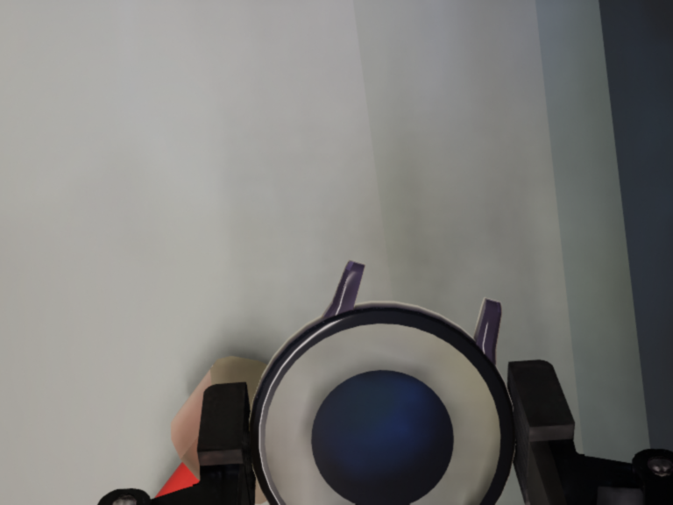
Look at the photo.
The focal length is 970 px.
In the actual world, point (672, 457) is how far from point (541, 428)? 0.021 m
What's the distance from my viewpoint to point (360, 362)? 0.172 m
Camera distance of point (672, 457)? 0.154 m
Checking: how far is point (360, 362) from point (210, 426)? 0.029 m
the depth at point (221, 447)? 0.162 m
What's the range from the camera to point (300, 433)? 0.173 m
